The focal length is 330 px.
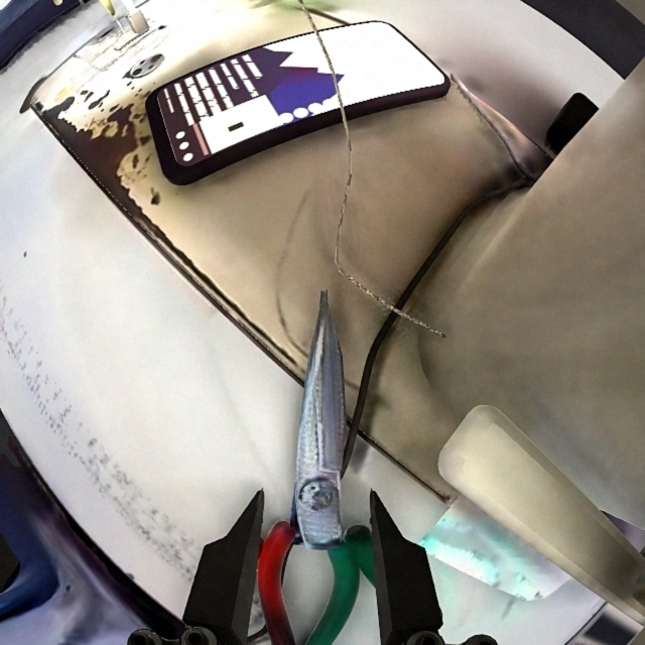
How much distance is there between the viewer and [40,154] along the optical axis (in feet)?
0.479

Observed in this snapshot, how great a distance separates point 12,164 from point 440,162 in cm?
28.5

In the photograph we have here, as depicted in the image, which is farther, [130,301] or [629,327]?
[130,301]

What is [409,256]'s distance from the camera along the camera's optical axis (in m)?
0.134

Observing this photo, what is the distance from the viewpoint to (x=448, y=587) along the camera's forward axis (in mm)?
111

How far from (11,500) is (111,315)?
0.538 feet

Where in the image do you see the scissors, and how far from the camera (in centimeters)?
(320, 390), 11.8 centimeters

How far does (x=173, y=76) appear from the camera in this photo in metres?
0.152

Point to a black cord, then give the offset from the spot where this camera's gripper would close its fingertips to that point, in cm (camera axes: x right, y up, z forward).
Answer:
(361,401), offset (1.7, 3.4, 0.9)

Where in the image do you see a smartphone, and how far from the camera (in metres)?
(293, 72), 0.139 metres

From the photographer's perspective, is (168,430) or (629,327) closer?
(629,327)

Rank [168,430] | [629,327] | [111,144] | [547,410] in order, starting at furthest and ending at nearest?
1. [111,144]
2. [168,430]
3. [547,410]
4. [629,327]

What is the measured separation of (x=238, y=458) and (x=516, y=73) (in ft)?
0.926

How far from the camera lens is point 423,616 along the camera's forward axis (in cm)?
5.5

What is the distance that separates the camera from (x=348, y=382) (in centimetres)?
12.6

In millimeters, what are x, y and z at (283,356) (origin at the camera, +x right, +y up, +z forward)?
(-15, -13, 127)

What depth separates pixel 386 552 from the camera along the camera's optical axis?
3.01 inches

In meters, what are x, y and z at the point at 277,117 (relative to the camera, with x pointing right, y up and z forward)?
(-0.021, 0.096, 0.134)

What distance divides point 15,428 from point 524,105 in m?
0.355

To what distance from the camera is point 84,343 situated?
5.03 inches
